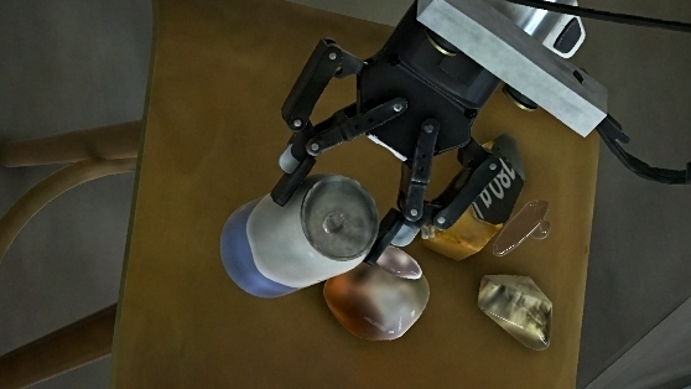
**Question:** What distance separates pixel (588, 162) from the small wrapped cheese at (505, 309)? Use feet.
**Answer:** Around 0.5 feet, point to point.

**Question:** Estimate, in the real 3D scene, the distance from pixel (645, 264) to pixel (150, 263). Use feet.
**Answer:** It's about 3.2 feet.

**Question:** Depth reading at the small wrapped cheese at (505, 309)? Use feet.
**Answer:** Estimated at 7.3 feet.

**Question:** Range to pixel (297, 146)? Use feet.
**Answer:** Somewhere near 6.6 feet.

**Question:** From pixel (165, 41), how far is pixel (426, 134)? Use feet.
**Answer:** Close to 0.9 feet.

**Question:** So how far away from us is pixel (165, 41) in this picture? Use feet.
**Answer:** The depth is 7.2 feet.

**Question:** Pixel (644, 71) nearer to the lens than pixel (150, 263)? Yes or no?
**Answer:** No.

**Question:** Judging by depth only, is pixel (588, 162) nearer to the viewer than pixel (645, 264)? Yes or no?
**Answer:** Yes.

